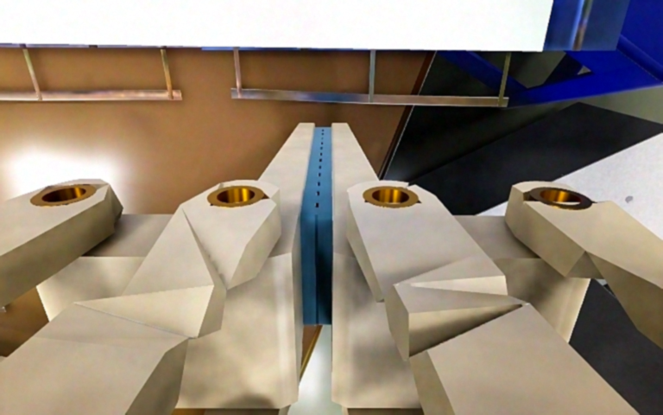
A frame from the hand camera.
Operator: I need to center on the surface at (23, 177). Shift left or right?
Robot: left
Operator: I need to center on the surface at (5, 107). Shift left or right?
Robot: left
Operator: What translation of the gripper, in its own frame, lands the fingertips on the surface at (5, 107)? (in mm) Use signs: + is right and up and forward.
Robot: (-90, 13, 12)
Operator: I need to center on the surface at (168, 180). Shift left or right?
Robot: left
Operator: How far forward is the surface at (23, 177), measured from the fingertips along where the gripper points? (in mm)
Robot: 12
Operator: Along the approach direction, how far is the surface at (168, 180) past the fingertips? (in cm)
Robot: 1.2
